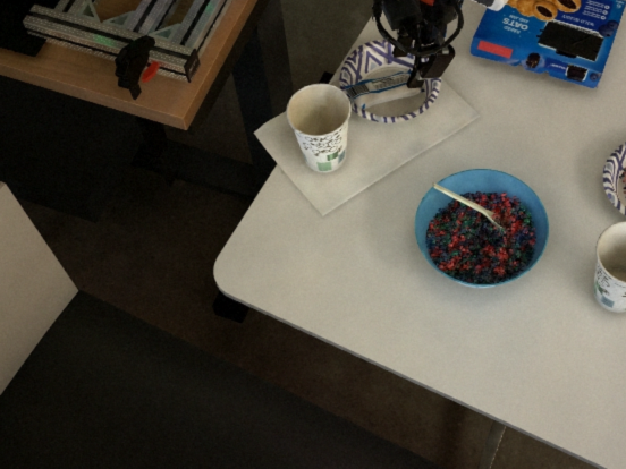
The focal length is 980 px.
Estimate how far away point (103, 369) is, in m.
1.546
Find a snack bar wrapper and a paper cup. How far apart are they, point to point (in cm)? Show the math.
Snack bar wrapper: at (377, 93), depth ≈ 143.8 cm
Paper cup: at (310, 113), depth ≈ 139.5 cm
Offset in the image plane ≈ 10.2 cm
Depth offset = 143.8 − 139.5 = 4.3 cm
Distance = √(offset in the image plane² + depth offset²) = √(10.2² + 4.3²) = 11.1 cm
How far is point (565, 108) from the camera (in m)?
1.454
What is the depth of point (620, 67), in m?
1.487
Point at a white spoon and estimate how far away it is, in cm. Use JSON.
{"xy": [490, 213], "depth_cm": 133.3}
